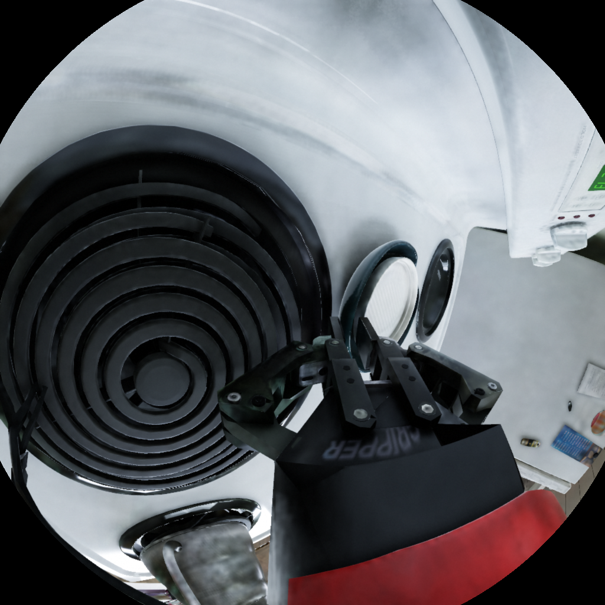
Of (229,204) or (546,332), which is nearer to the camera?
(229,204)

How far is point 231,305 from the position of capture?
0.349 ft

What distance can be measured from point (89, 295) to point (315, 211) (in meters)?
0.134

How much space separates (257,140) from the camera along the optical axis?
0.105m

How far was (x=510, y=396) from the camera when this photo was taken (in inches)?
19.56

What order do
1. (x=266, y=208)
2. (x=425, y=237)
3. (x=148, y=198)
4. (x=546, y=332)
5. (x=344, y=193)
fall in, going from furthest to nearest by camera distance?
(x=546, y=332)
(x=425, y=237)
(x=344, y=193)
(x=266, y=208)
(x=148, y=198)

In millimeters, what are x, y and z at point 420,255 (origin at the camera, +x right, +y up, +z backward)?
(153, 61, -276)

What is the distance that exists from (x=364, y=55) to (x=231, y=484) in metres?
0.341

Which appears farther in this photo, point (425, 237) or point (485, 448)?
point (425, 237)

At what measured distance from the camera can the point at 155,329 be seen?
0.083 m

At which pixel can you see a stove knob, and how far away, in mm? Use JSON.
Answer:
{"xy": [559, 233], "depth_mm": 126}

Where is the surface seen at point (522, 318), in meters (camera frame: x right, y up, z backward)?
(0.651, -0.048, -0.479)

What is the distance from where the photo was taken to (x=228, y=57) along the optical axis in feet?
0.223

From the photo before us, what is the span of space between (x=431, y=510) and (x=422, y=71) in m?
0.186

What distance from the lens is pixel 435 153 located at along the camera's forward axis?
17.8 cm

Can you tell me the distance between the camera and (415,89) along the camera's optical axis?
0.315ft

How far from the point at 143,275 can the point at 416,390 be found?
0.113m

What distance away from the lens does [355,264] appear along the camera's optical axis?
0.190 m
